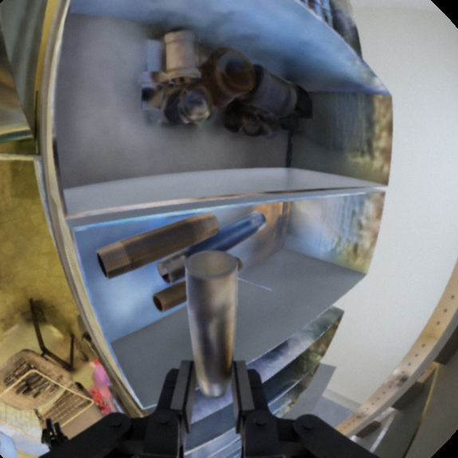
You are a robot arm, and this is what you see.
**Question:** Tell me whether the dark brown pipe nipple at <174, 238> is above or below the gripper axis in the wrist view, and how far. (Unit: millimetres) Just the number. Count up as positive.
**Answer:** +68

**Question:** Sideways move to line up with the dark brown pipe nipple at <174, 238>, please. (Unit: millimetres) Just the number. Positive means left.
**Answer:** +29

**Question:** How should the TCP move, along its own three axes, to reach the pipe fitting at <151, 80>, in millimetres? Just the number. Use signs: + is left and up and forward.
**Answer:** [+40, +174, +35]

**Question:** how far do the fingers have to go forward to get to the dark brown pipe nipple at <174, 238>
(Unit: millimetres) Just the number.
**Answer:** 66

